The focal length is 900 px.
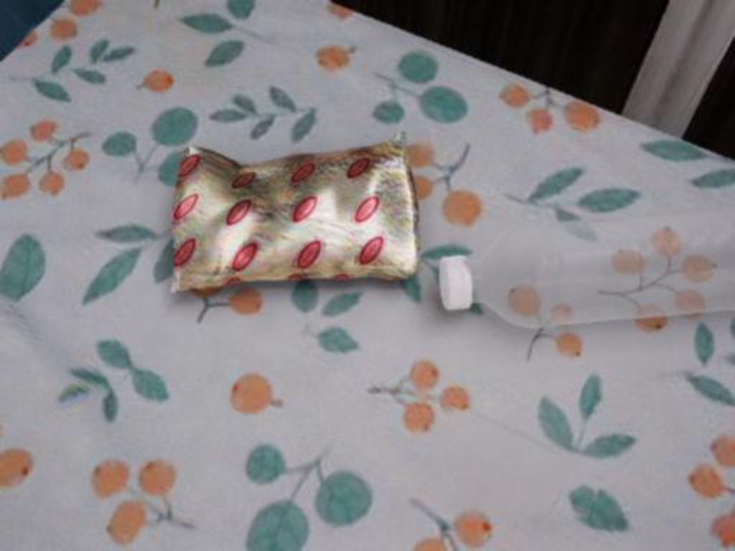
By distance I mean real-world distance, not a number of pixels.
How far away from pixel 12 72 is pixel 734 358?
0.53 metres

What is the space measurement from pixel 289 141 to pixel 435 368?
0.645ft

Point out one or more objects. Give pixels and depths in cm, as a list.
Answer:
- gold snack bag [292, 233]: 53.5 cm
- clear plastic bottle [633, 261]: 51.2 cm

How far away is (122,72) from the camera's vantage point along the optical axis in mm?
650

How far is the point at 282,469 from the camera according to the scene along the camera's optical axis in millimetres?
498

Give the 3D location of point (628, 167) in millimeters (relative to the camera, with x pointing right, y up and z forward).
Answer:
(180, 75, 622)

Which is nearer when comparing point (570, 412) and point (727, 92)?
point (570, 412)

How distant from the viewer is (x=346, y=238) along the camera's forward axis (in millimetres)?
539

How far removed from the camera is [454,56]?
672 millimetres

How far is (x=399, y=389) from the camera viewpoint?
52.7 cm

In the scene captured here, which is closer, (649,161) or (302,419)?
(302,419)

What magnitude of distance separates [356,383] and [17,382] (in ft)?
0.64

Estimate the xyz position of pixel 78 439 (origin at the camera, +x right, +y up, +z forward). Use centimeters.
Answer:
(-16.1, -9.1, 50.0)

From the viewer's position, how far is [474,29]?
3.174ft

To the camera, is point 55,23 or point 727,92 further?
point 727,92

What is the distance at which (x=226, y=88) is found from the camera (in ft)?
2.12

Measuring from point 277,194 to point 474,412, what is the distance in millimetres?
175

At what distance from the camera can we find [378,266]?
0.54 metres
